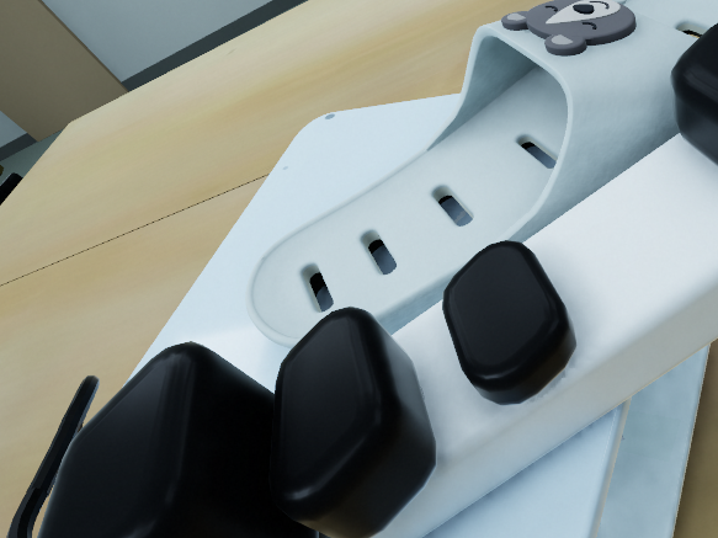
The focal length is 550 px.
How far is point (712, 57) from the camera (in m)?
0.151
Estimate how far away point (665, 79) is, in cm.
18.2
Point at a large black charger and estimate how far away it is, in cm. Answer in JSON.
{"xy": [154, 465], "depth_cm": 11.2}
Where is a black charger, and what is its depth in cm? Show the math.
Location: (326, 438)
Edge pixels: (273, 419), (433, 430)
Apparent size = √((433 - 273)² + (430 - 419)²) = 160 px
Physical size ≈ 4.0 cm
Depth = focal length · physical size / apparent size = 550 · 4.0 / 160 = 13.8 cm
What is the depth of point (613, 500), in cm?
29.0
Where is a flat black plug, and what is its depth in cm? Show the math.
Location: (536, 326)
Edge pixels: (456, 353), (557, 294)
Apparent size = √((557 - 456)² + (353 - 294)²) = 117 px
Physical size ≈ 3.0 cm
Depth = focal length · physical size / apparent size = 550 · 3.0 / 117 = 14.1 cm
